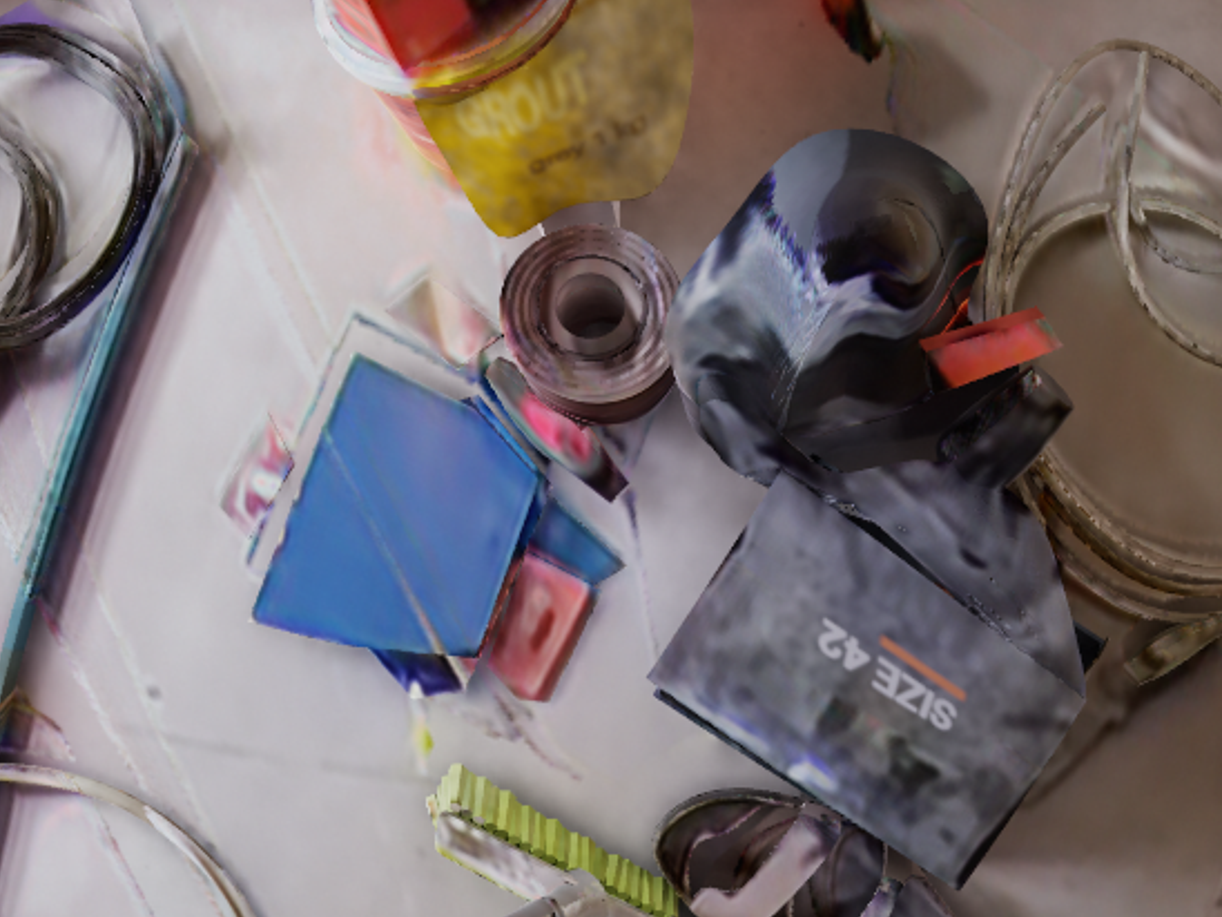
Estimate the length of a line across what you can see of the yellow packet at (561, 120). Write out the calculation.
True size: about 17.5 cm
Edges: (470, 202), (690, 6)
Apparent size = sqrt((690 - 470)^2 + (202 - 6)^2) = 295 px
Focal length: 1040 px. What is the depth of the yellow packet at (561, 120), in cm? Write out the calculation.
Distance from the camera = focal length * true size / apparent size = 1040 * 17.5 / 295 = 61.7 cm
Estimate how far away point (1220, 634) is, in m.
0.580
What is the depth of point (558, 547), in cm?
65.9
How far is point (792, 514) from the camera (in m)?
0.529
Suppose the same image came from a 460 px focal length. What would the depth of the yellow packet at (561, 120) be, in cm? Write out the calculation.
Distance from the camera = focal length * true size / apparent size = 460 * 17.5 / 295 = 27.3 cm
